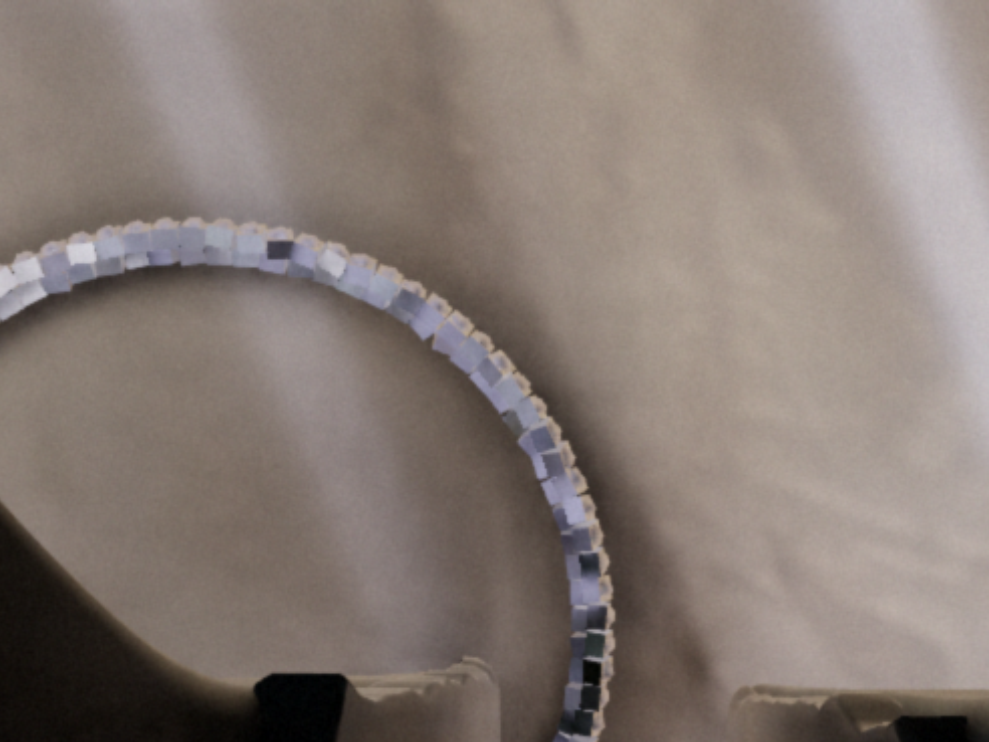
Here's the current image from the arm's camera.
In the photo, the silver bracelet at <246, 252> is found to the left of the gripper.
The side of the gripper that the point at <873, 17> is on is the right.
From the viewpoint of this photo, the point at <638, 539> is 13.0 centimeters away.
Measured sideways from the fingers, the position of the point at <638, 539> is 0.3 centimeters right.
The z-distance from the camera to the silver bracelet at <246, 252> is 12.1 centimeters.
The point at <664, 125> sits 4.4 centimeters from the gripper's fingertips.
The fingertips would draw even with the point at <873, 17> after a forward move of 4.1 centimeters.
